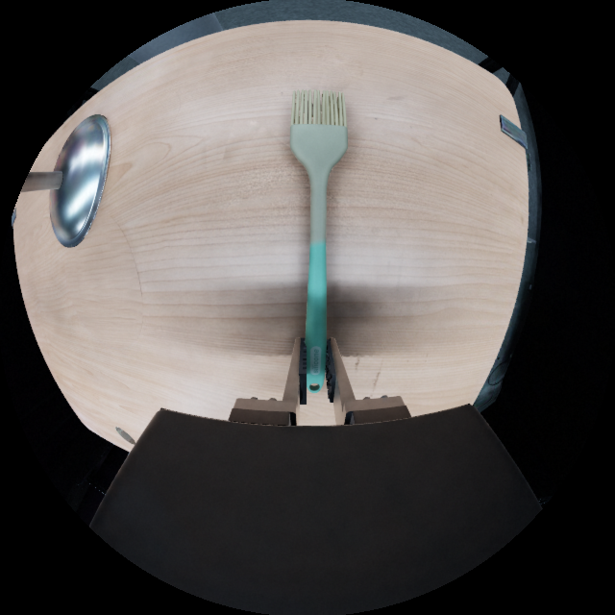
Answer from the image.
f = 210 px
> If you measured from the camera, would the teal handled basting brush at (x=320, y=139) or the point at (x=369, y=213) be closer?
The teal handled basting brush at (x=320, y=139).
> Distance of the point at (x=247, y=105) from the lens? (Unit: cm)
~9.2 cm.
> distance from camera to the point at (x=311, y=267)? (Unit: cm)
~11.6 cm.
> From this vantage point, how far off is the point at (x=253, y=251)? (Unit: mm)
~130 mm.
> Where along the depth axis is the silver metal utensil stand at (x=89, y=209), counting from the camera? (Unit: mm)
~106 mm.
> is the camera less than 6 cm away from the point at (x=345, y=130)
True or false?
False.
